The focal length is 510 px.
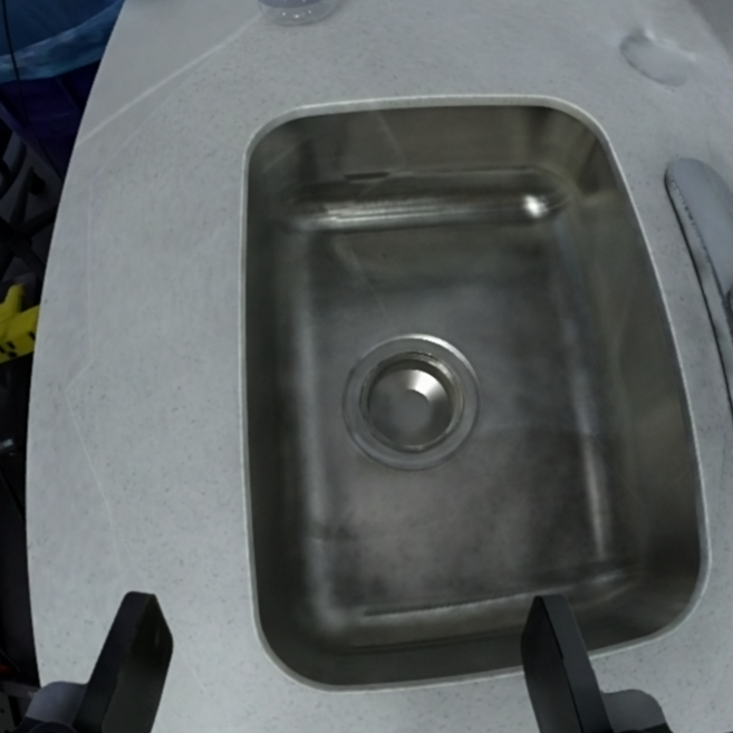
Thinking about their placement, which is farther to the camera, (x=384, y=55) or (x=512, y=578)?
(x=512, y=578)

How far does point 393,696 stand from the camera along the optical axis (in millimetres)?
231

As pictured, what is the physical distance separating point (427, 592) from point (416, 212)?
0.342 m

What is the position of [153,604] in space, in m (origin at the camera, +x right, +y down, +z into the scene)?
(-0.047, 0.053, 0.099)

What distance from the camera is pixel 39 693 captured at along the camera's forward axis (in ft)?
0.235

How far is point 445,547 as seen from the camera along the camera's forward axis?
39.2 cm

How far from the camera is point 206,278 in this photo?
302mm

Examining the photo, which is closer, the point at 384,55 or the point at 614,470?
the point at 384,55

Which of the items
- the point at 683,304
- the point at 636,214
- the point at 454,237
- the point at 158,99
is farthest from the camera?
the point at 454,237

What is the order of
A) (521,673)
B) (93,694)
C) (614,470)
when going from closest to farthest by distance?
(93,694) → (521,673) → (614,470)

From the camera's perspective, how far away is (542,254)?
460 mm

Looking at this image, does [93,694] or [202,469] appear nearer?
[93,694]

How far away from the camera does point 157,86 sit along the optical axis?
356mm

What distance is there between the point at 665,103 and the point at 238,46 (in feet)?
1.198

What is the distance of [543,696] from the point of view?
0.287ft

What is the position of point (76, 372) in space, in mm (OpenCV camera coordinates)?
(-184, 4, 288)

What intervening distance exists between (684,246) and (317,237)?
0.321 meters

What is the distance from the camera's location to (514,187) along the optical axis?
461 millimetres

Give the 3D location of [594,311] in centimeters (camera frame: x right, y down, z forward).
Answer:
(20.0, -4.8, 41.6)

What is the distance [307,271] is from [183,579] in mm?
298

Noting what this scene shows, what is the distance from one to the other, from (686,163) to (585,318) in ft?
0.543

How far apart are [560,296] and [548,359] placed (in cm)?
6.3

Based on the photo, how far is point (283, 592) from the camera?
35.2 cm
